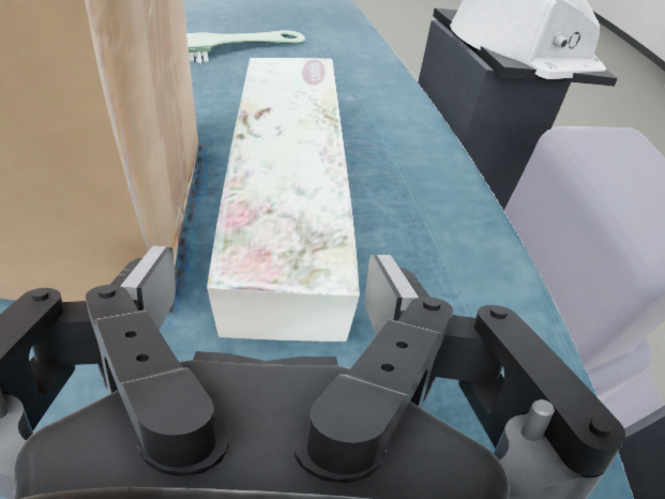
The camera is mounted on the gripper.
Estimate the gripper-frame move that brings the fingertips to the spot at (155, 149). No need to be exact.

left 2 inches, up 2 inches, forward 1 inch

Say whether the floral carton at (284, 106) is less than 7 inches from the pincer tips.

yes

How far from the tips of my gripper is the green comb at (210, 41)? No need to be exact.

11 inches

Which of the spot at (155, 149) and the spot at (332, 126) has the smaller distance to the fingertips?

the spot at (155, 149)

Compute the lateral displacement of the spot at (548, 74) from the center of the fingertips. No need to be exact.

right 12 inches

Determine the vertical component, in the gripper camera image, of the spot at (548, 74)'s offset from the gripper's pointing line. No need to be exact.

up 4 inches

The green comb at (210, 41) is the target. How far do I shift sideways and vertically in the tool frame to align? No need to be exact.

left 2 inches, up 5 inches

